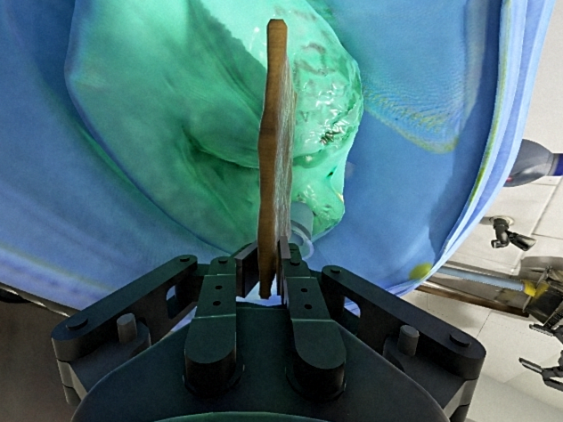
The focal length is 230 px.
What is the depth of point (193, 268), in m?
0.111
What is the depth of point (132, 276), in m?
0.137
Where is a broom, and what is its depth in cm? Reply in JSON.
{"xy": [543, 308], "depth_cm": 62.6}
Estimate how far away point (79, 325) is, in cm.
6.9
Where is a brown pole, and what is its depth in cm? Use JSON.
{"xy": [467, 298], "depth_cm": 81.7}
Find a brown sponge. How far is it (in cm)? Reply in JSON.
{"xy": [279, 151], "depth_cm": 12.0}
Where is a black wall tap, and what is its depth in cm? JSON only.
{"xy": [500, 229], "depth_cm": 51.5}
